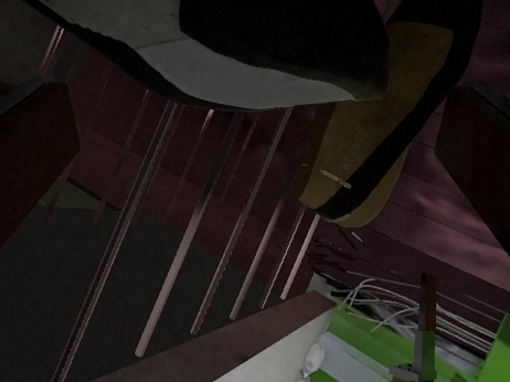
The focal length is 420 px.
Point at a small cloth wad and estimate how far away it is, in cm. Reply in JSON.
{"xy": [317, 350], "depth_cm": 42.4}
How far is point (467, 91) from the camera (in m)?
0.077
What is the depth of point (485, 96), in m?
0.073
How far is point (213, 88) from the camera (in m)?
0.165
